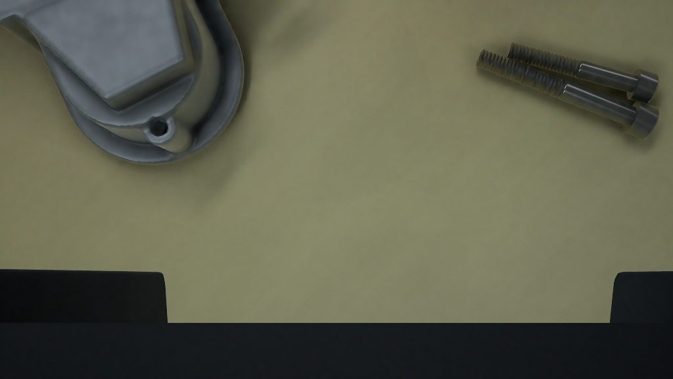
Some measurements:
Query: What side-to-side motion aligns the claw with the bolt at x=643, y=91?
Result: right 2.9 inches
Query: Project the fingertip-to-bolt at x=643, y=91 vector onto the approach axis: how long is it?
Result: 3.7 inches
Query: Please report the up or down distance, in the wrist camera image, between the gripper's pointing line and the bolt at x=643, y=91.
Result: up 0.9 inches
